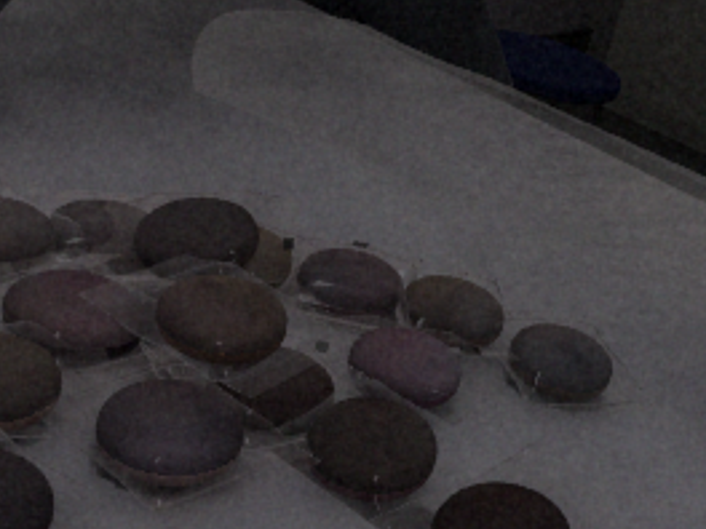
[request] Tell me how far it is between the reddish-purple wrapped disc @ (38, 303) and the clear plastic sheet @ (640, 241). (in inches) Answer in JSON.
[reply] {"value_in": 12.8}
[request] What's the additional depth of the clear plastic sheet @ (640, 241) compared with pixel (589, 428) (inches)? Answer in JSON.
[reply] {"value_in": 5.9}
[request] depth of pixel (455, 4)
(in inches) Answer in JSON.
[reply] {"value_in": 40.5}
[request] The reddish-purple wrapped disc @ (38, 303) is how far from the camera (inches)? Answer in JSON.
[reply] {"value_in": 15.1}
[request] Please tell me the depth of the greyish-purple wrapped disc @ (199, 434) as seen from the camera. (in inches) Answer in JSON.
[reply] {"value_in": 13.2}
